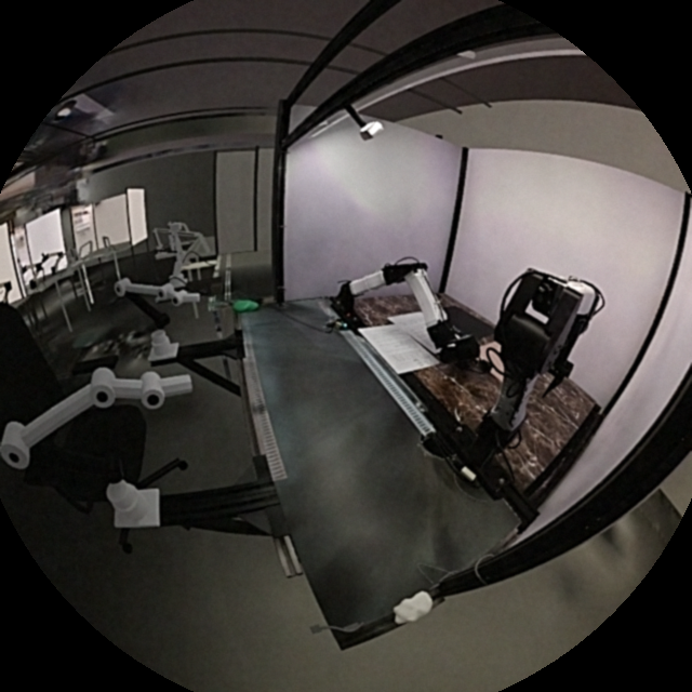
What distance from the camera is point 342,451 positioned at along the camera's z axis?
549 mm

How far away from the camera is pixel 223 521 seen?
0.449m

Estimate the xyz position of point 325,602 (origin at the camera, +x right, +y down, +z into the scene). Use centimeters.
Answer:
(-3.2, 41.0, 27.1)

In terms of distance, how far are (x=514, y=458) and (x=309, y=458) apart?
1.689 ft

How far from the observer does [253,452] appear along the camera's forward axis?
51.8 centimetres

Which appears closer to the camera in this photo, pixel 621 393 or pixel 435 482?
pixel 435 482

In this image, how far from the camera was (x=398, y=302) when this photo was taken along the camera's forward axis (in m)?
1.326

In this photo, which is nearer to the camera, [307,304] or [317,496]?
[317,496]

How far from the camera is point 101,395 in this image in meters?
0.229

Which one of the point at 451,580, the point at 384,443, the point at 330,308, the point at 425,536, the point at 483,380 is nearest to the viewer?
the point at 451,580

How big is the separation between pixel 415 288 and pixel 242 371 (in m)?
0.602

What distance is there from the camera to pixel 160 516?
33.8cm

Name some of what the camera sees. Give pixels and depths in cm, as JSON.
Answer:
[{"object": "white paper", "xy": [408, 349], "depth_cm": 93.3}]

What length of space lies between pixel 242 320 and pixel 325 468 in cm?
74.0

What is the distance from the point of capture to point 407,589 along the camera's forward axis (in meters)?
0.292

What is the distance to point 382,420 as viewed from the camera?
638 mm

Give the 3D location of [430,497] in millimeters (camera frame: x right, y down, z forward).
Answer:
(175, 313, 454)

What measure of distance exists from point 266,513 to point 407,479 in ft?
0.964
